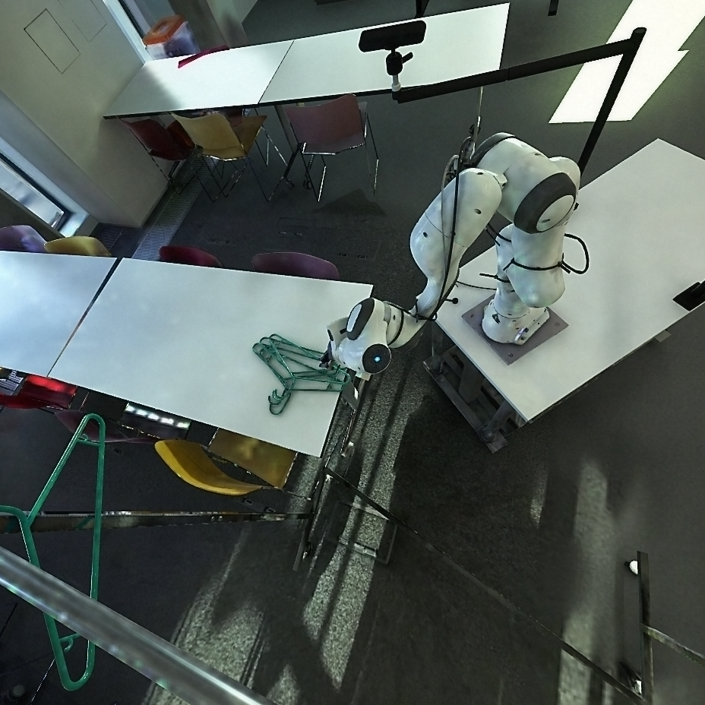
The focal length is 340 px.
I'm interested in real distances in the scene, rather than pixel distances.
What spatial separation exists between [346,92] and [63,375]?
2275 mm

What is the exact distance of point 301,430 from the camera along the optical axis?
48.94 inches

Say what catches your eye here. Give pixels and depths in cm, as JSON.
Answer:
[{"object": "yellow chair", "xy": [195, 469], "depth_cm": 136.0}, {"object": "metal clothes rack", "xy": [222, 700], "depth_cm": 25.2}, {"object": "green hanger", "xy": [26, 532], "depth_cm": 45.9}]

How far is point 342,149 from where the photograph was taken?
7.993 feet

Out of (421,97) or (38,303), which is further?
(38,303)

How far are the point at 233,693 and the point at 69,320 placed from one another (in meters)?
2.14

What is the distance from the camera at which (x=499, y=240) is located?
0.94m

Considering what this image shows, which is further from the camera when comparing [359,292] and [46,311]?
[46,311]

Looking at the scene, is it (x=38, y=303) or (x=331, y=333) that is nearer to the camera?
(x=331, y=333)

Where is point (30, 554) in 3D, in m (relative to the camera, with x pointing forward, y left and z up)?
(0.455, 0.452, -0.285)

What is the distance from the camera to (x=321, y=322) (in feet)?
4.69

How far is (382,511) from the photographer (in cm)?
159.7

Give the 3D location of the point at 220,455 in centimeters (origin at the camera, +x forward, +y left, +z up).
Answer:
(161.7, 64.4, -50.7)

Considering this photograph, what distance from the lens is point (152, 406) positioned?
1.43 meters

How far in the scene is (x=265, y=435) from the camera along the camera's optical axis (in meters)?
1.26

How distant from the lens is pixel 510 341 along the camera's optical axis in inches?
46.28

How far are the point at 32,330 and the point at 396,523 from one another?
2192 mm

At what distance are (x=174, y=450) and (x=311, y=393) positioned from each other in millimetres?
641
